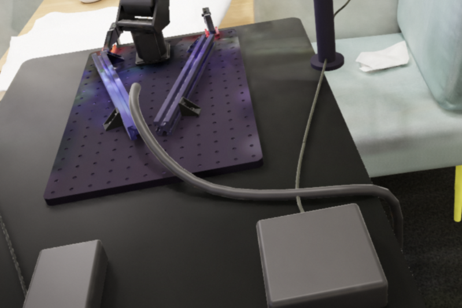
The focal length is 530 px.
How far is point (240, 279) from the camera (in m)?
0.589
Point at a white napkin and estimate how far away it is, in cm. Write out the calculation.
Position in the image: (383, 62)
Edge pixels: (360, 64), (407, 51)
Span in the image = √((407 − 360)² + (64 − 51)²) = 49 px
Real span ≈ 15.3 cm
Distance from the camera = focal length × real span ÷ span in the image = 530 × 15.3 ÷ 49 = 165.5 cm
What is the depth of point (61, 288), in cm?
56.1
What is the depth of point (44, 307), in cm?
54.2
